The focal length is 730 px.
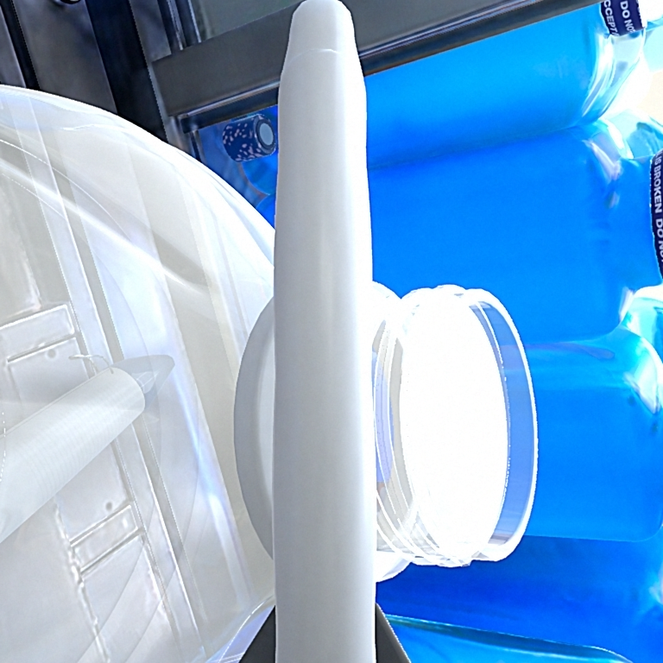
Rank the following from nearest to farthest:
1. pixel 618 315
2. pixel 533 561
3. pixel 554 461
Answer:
pixel 618 315 < pixel 554 461 < pixel 533 561

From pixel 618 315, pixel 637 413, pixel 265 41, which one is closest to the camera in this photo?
pixel 265 41

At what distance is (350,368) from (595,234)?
56.9cm

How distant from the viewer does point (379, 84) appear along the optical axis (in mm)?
654

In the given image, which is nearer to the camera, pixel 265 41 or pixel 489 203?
pixel 265 41

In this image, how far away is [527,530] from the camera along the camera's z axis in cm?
74.3

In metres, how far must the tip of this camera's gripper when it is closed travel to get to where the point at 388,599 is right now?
0.785

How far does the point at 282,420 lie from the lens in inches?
2.43

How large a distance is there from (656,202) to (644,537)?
320 millimetres

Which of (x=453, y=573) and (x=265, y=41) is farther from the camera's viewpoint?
(x=453, y=573)

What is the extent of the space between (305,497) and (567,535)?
0.732 meters

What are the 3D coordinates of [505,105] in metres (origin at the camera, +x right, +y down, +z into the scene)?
(0.144, -0.187, 0.608)

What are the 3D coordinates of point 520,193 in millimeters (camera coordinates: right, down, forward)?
(155, -113, 600)

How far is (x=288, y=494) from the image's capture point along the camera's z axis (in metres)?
0.060

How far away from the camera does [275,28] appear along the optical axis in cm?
54.1

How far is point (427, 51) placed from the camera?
19.93 inches

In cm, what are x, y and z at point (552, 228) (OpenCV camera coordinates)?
(18.0, -8.4, 59.5)

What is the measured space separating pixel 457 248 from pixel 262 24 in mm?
244

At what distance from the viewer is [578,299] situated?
23.68 inches

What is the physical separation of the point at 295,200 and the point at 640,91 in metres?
0.840

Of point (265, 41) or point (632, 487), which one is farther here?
point (632, 487)

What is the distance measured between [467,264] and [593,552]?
0.367 m

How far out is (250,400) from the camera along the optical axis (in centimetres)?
11.4

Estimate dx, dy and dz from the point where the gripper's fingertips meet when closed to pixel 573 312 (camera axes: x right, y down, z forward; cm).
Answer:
(20.1, -5.9, 50.3)

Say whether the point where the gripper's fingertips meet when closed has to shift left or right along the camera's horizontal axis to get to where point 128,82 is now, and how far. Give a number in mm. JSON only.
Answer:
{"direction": "left", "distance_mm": 170}

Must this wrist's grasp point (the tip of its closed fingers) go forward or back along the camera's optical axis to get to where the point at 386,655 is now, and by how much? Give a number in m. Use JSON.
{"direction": "back", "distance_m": 0.020}

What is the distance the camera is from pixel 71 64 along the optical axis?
1.945ft
